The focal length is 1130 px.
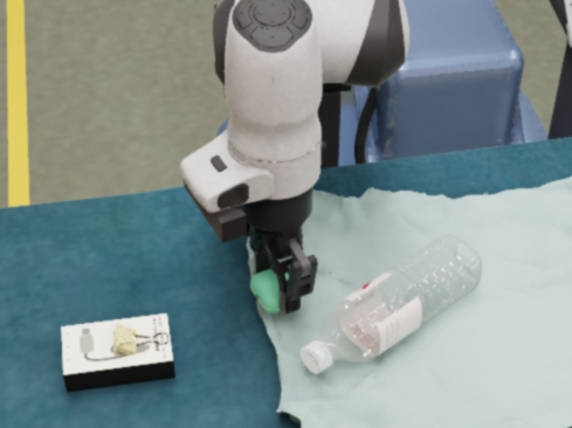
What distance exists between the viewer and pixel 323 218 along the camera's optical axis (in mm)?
1338

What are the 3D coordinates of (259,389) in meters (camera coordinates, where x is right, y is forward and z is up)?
(-0.028, 1.155, -0.180)

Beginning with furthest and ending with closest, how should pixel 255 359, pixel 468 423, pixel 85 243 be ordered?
pixel 85 243 > pixel 255 359 > pixel 468 423

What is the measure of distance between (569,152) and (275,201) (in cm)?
52.0

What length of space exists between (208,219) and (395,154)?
62.6cm

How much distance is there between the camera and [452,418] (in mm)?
1114

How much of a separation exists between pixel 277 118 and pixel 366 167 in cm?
42.7

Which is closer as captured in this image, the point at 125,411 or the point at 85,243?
the point at 125,411

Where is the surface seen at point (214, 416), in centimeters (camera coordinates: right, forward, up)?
(-7.2, 112.9, -20.3)

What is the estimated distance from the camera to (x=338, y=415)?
3.611 feet

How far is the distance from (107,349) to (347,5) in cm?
42.1

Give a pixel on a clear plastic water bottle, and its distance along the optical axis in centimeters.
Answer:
(405, 291), 116.5 centimeters

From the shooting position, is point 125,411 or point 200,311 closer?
point 125,411

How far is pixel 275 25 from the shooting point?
97.4 centimetres

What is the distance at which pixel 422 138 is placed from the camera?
1.641 m

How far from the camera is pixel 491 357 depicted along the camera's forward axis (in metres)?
1.180

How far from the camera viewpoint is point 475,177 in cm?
140.3

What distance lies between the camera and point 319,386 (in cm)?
115.0
